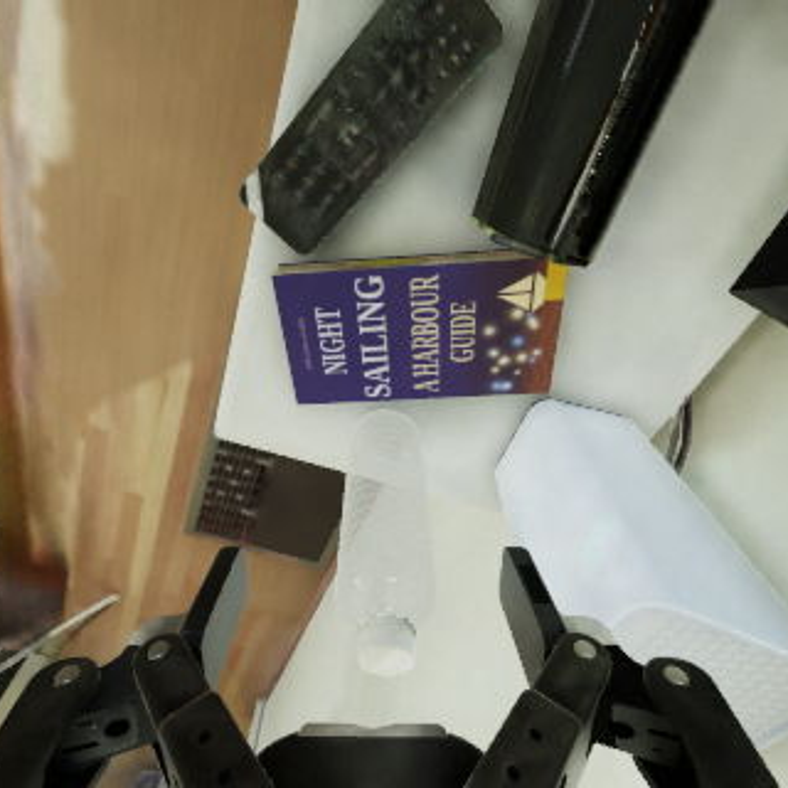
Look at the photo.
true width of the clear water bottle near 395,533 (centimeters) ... 6
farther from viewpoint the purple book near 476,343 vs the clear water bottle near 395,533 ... purple book
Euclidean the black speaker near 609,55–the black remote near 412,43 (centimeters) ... 10
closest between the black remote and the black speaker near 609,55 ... black speaker
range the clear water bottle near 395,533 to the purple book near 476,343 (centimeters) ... 14
